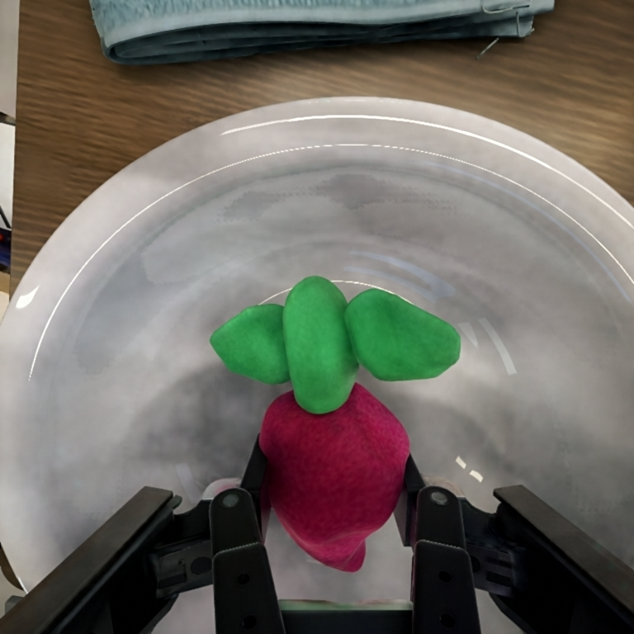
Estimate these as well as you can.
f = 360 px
what is distance of the spot at pixel (242, 92) to the camera
Answer: 0.147 m
The spot at pixel (610, 603) from the spot at pixel (114, 31), distance?
Answer: 0.211 m
From this vantage point, how far off is the spot at pixel (370, 390)?
Answer: 0.165 m
